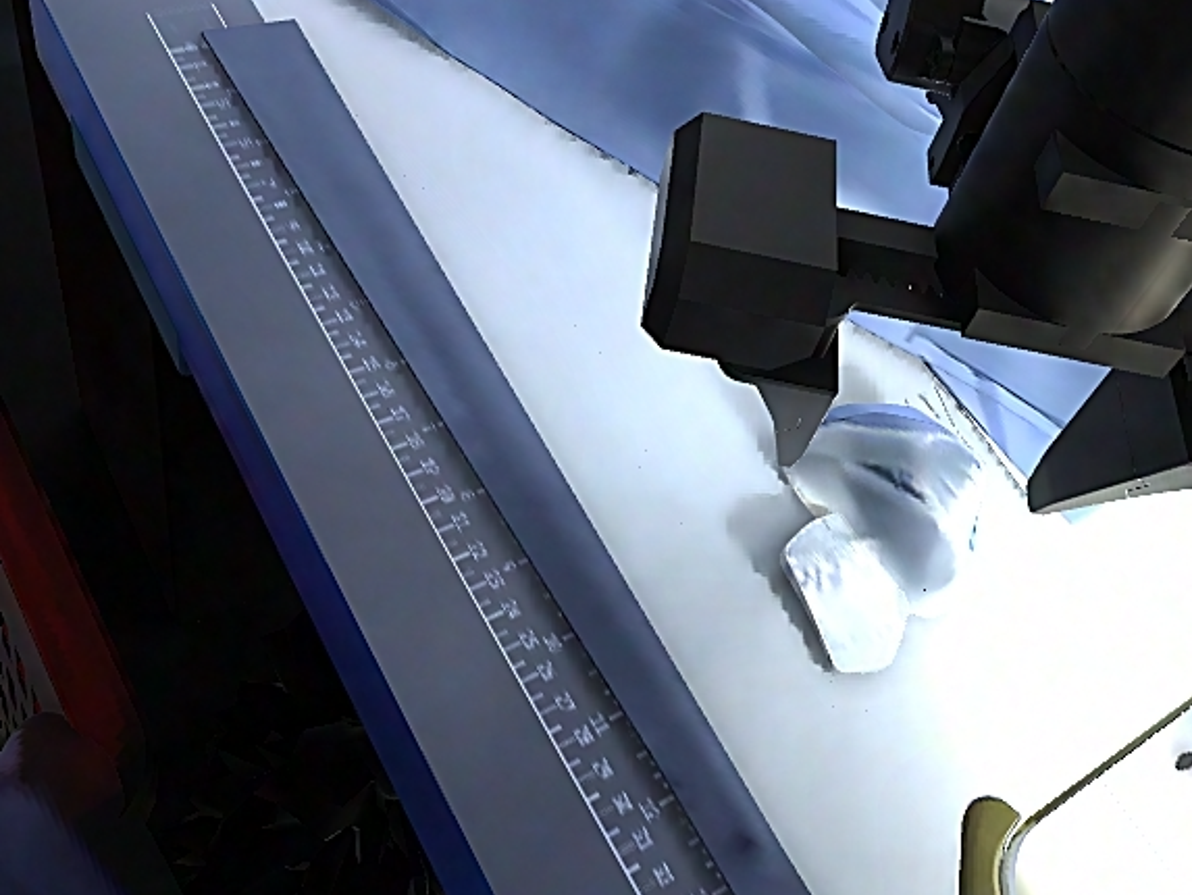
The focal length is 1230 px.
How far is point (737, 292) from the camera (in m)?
0.269
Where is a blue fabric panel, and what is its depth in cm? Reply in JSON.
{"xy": [999, 427], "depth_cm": 42.9}
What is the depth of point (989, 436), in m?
0.425
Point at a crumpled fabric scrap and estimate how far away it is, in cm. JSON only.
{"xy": [866, 569], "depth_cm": 37.7}
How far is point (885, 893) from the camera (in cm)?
32.1
